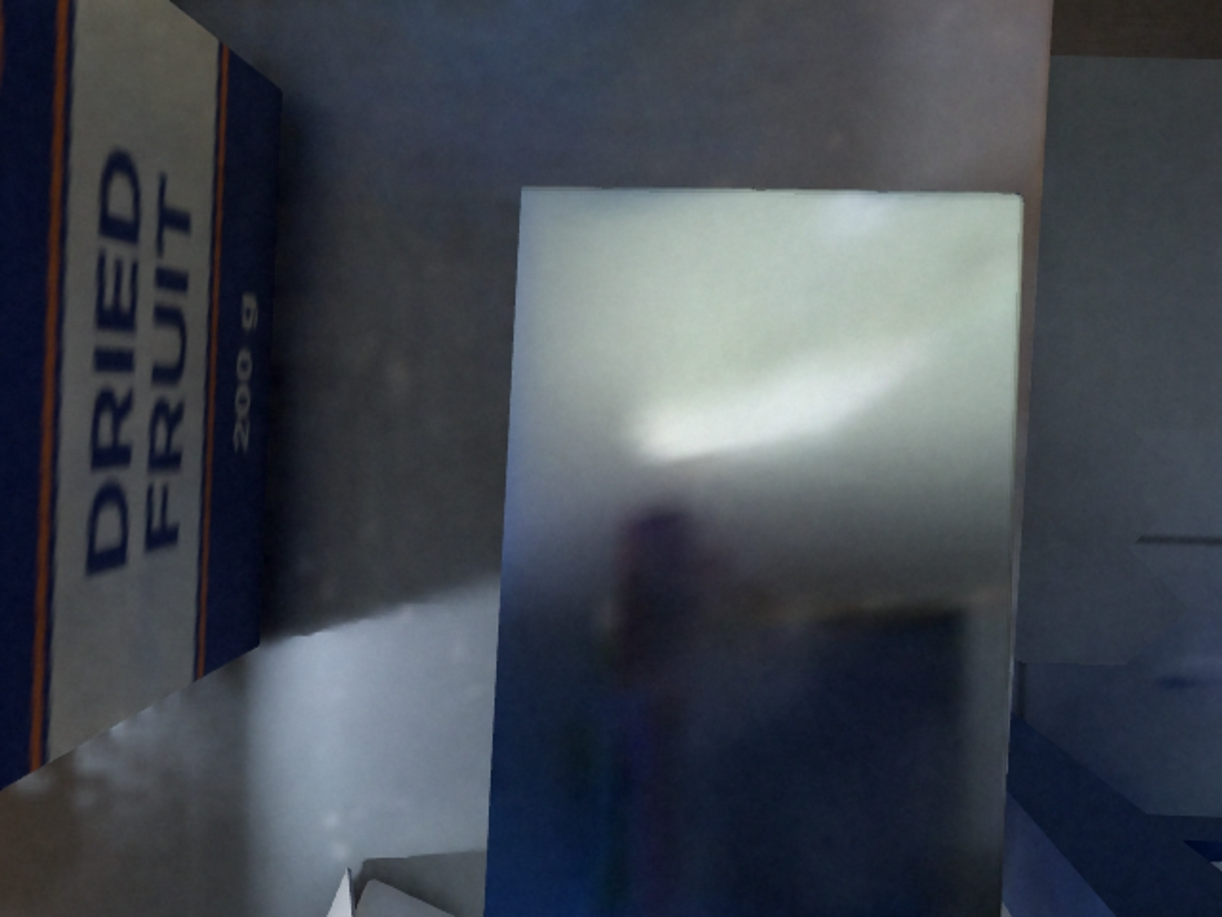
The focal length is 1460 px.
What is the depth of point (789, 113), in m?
0.281
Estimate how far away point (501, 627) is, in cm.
13.8
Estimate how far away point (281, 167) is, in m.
0.286
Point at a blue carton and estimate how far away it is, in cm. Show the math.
Position in the image: (772, 398)
Endpoints: (502, 546), (1011, 562)
Apparent span = √((1011 - 502)² + (562 - 546)²) = 509 px
Actual span ≈ 4.7 cm
Distance from the camera = focal length · actual span / apparent span = 1460 · 4.7 / 509 = 13.5 cm
